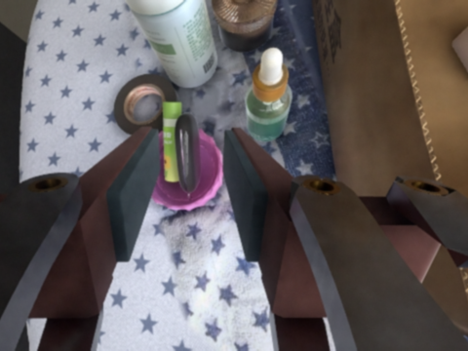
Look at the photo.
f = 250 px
> The glossy black oval case near (186, 141) and the white bottle near (181, 39): distance (millimetres)?
70 millimeters.
> Depth of the glossy black oval case near (186, 141) from the viewer (millimetres)?
174 millimeters.
> Hey, which is nearer the camera, the green dropper bottle near (270, 125) or the black jar near (231, 42)?
The green dropper bottle.
> Check the length of the glossy black oval case near (186, 141). Give it in millimetres.
61 millimeters.
> For this image, determine the depth of the white bottle near (181, 39). Give it in millimetres.
171 millimeters.
